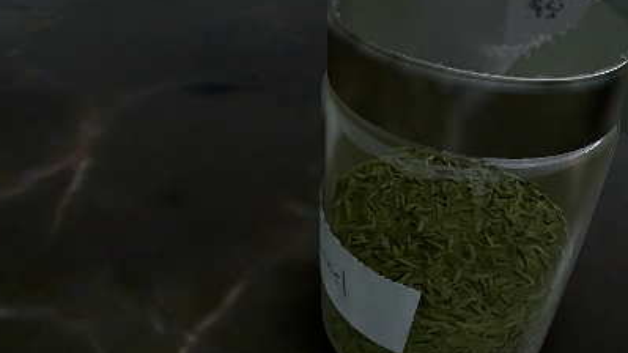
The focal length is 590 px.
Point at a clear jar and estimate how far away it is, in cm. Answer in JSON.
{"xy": [414, 270], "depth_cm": 13.9}
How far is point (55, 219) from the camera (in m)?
0.236
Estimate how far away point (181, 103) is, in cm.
32.0
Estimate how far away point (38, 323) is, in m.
0.189
